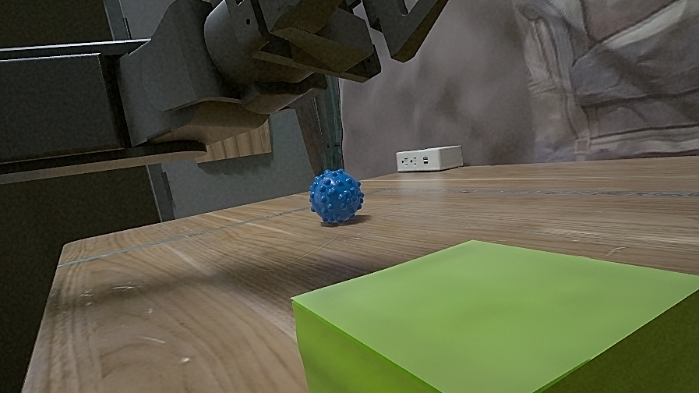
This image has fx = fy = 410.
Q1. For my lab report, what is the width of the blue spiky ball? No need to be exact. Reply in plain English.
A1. Somewhere near 6 cm.

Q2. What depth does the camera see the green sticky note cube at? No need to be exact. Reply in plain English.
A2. The green sticky note cube sits about 5 cm away.

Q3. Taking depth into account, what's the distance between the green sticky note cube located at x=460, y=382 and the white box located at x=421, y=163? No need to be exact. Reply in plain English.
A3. My estimate is 86 cm.

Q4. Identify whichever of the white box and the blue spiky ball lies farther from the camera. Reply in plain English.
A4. The farther one is the white box.

